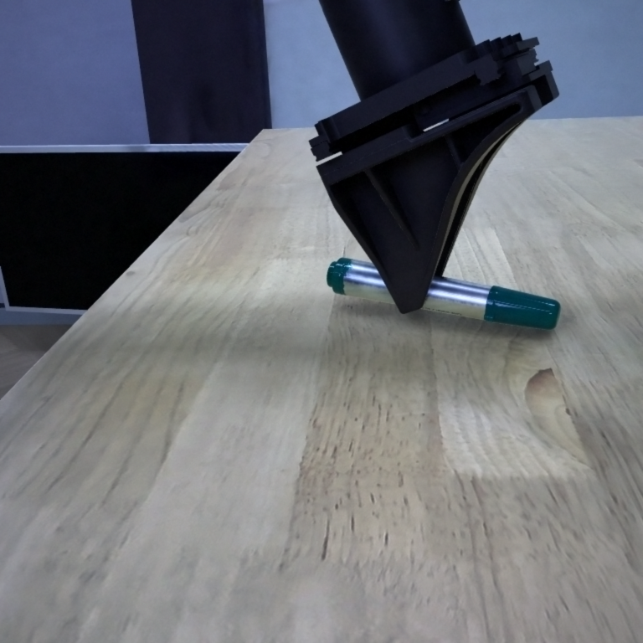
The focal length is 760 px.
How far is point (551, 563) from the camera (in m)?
0.22
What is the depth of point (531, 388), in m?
0.32
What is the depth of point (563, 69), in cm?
183.1
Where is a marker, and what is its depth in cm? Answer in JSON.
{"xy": [475, 296], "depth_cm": 36.9}
